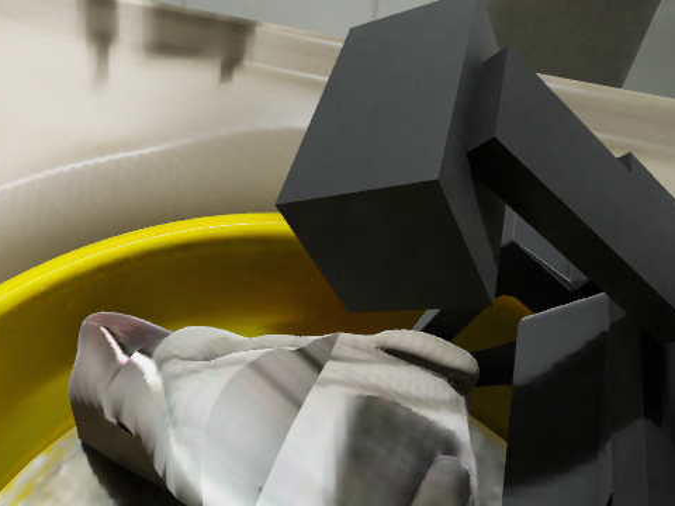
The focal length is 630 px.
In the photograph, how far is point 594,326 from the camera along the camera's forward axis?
0.13 meters

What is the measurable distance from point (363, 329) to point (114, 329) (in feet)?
0.39

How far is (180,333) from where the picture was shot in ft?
0.65

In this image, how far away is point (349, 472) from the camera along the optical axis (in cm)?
14.6

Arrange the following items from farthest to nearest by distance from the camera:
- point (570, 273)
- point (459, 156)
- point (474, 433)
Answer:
point (474, 433) > point (570, 273) > point (459, 156)

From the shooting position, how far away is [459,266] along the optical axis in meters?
0.08

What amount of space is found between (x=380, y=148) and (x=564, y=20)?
1.725 feet

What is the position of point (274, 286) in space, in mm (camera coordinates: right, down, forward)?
(-30, 16, 298)

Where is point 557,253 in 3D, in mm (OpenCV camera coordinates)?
(58, 0, 168)

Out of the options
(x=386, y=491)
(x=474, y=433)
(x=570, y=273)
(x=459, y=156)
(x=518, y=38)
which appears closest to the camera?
(x=459, y=156)

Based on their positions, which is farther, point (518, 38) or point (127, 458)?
point (518, 38)

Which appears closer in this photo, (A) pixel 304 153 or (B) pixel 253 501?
(A) pixel 304 153

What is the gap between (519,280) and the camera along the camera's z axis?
166mm

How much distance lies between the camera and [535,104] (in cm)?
8.9

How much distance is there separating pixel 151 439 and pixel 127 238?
11.6 centimetres

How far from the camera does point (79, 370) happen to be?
23.4 cm

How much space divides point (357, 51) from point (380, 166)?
31mm

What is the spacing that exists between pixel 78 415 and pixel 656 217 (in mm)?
224

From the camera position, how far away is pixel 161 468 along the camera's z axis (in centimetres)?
17.0

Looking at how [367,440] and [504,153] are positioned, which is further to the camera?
[367,440]

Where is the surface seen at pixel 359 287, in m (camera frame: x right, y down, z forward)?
(0.003, 0.005, 0.090)

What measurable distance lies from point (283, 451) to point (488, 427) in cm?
17.4

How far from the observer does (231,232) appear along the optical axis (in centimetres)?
27.8
